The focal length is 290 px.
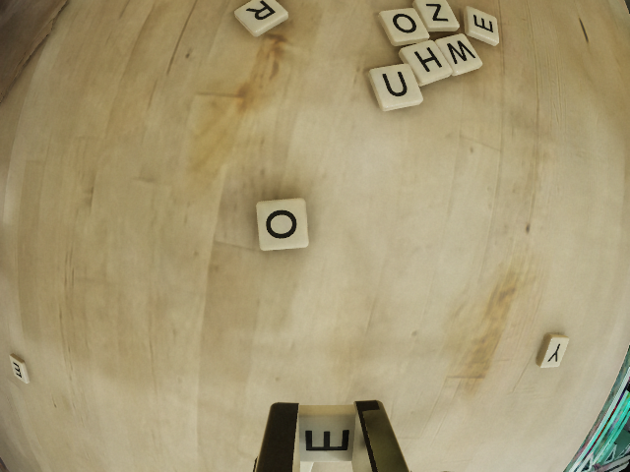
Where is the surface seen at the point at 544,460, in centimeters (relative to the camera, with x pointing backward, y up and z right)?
(-12.9, -17.6, 18.0)

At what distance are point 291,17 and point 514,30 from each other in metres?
0.12

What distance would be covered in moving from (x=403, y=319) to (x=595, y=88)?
0.19 m

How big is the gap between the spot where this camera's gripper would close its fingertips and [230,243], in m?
0.08

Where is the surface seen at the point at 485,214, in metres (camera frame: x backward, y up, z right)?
(-0.115, 0.009, 0.076)

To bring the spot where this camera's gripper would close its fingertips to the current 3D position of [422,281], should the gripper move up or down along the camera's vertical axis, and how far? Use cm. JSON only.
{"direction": "up", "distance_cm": 3.3}

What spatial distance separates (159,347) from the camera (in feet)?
0.39

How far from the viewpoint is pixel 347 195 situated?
0.11 metres

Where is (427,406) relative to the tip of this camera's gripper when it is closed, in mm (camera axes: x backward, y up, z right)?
(-55, -34, 53)

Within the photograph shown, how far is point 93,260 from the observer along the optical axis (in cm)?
11.6

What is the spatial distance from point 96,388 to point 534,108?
28.7 centimetres

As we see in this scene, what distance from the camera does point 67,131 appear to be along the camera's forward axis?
0.365 ft

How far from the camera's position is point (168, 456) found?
0.410 feet

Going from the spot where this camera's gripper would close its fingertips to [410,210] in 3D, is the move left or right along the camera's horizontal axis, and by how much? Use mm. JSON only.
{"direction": "right", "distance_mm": 36}

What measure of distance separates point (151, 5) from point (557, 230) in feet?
0.81

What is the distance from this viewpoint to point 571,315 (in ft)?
0.39

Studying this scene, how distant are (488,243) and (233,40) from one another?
148mm

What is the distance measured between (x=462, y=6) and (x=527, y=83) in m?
0.05

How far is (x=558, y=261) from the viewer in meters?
0.12

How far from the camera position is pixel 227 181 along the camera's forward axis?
11.4cm

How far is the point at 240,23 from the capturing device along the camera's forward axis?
10.8cm

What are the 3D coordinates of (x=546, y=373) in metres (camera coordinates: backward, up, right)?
(-0.122, -0.081, 0.137)
